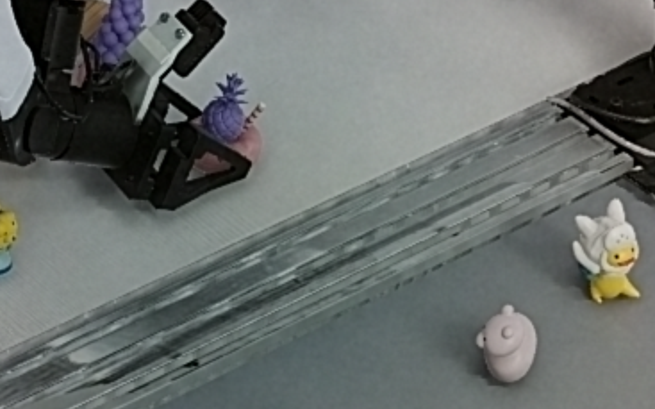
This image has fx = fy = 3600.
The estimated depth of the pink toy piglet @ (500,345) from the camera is 2.49 m.
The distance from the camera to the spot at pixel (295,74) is 2.81 m.
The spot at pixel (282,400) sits 2.50 m from the camera.
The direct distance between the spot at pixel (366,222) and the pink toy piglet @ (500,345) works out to 0.19 m.
